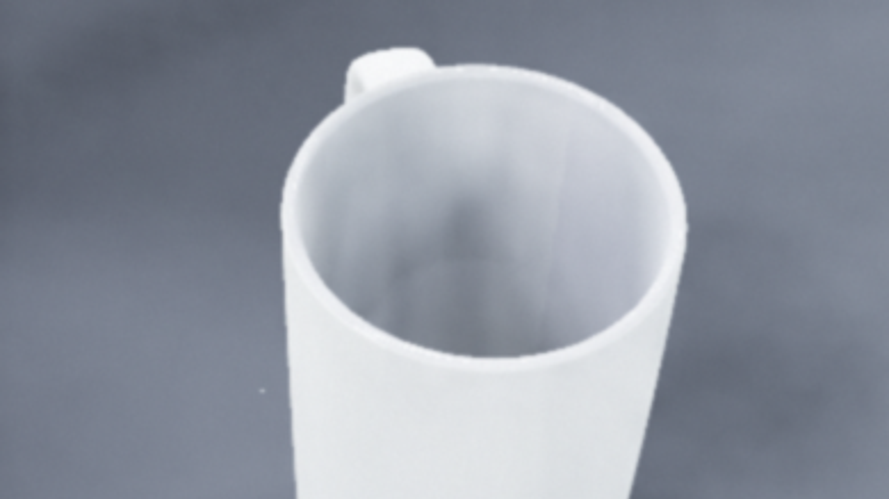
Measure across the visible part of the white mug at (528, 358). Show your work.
Real span ≈ 7.8 cm
Edges: (290, 358), (660, 358)
Apparent span = 660 - 290 = 370 px
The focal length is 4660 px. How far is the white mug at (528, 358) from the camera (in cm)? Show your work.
Depth = focal length × real span / apparent span = 4660 × 7.8 / 370 = 98.2 cm
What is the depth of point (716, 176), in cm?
115.9
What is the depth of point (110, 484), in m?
1.083
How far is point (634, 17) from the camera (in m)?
1.192
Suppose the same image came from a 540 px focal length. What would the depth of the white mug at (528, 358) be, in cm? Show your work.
Depth = focal length × real span / apparent span = 540 × 7.8 / 370 = 11.4 cm
